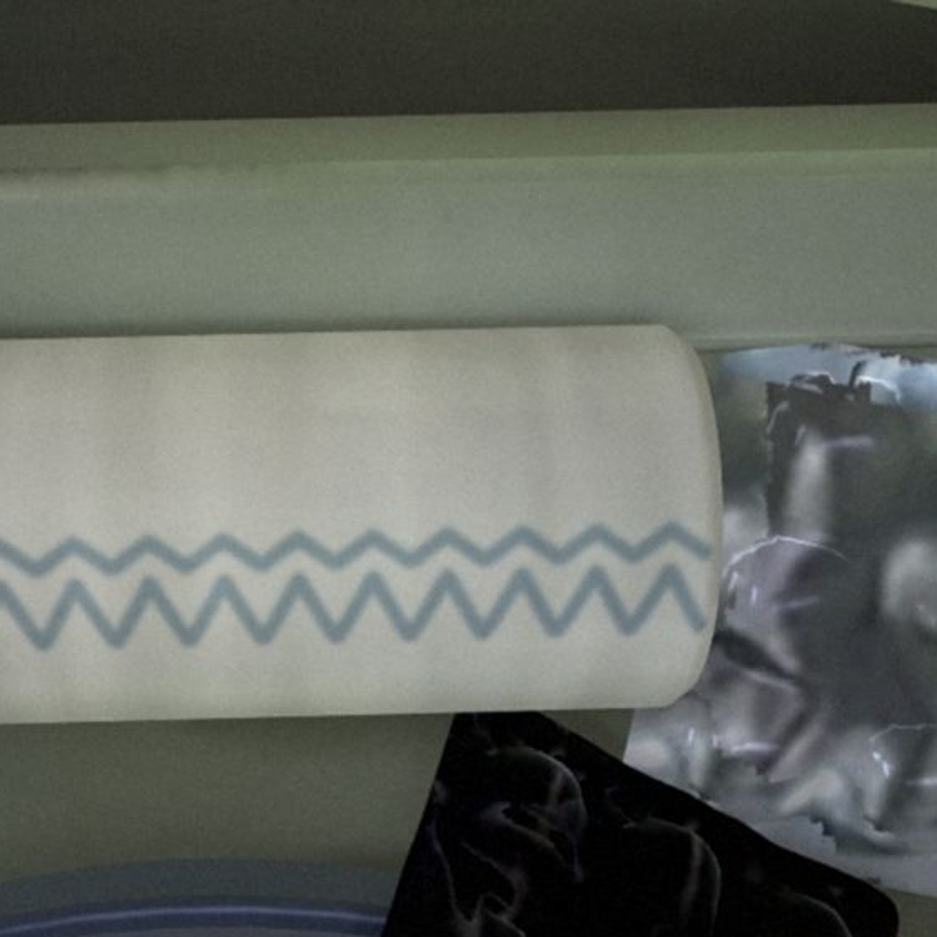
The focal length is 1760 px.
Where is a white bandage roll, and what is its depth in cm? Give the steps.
Location: (258, 588)
Edge pixels: (272, 334), (282, 716)
Apparent size = √((282 − 272)² + (716 − 334)²) = 382 px
True size ≈ 3.5 cm
Distance from the camera = focal length × true size ÷ apparent size = 1760 × 3.5 ÷ 382 = 16.1 cm
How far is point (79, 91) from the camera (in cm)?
28.1
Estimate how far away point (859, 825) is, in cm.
19.9
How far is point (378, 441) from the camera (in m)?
0.15
